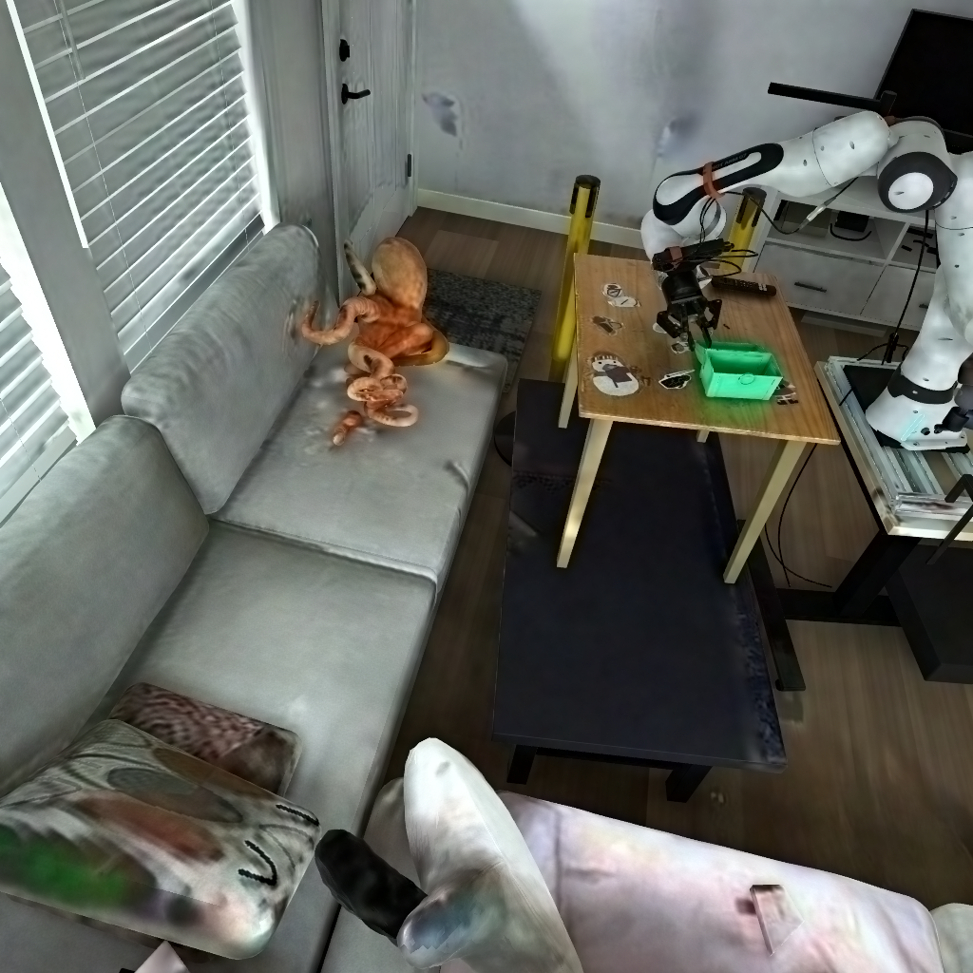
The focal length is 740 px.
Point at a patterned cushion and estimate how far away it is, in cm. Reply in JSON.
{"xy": [185, 845], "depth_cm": 109.2}
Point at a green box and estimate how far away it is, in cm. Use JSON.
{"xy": [749, 366], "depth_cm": 150.2}
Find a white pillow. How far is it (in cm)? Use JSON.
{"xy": [483, 898], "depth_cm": 103.6}
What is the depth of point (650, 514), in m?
1.941
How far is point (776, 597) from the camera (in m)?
2.261
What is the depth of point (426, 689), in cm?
203.2
